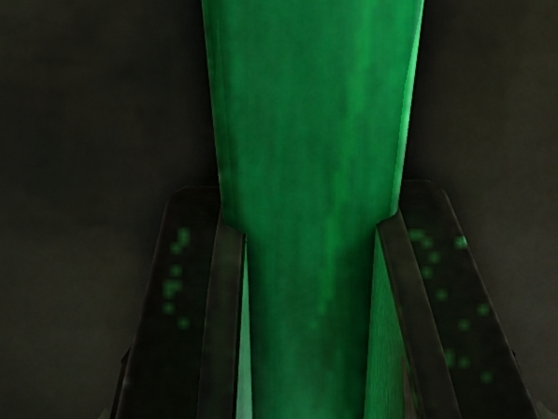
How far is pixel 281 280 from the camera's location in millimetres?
65

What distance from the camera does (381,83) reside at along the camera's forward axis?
60 mm

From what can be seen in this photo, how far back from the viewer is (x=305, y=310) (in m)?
0.07

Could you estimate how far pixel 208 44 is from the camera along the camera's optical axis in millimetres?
60

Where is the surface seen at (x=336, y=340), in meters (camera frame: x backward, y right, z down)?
(-0.067, 0.004, 0.009)

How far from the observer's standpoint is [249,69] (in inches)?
2.33

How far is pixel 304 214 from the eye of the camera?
6.3 cm

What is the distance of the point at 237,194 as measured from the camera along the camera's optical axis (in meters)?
0.06

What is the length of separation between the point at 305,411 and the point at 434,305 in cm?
1.9

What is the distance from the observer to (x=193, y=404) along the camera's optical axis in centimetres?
4.7

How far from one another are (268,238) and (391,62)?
1.4 cm

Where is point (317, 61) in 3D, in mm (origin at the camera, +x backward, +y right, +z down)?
(-59, 2, -9)

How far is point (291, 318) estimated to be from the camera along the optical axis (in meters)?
0.07

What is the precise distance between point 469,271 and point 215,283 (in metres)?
0.02

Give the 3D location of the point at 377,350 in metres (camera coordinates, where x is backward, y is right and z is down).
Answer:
(-0.063, 0.007, 0.009)
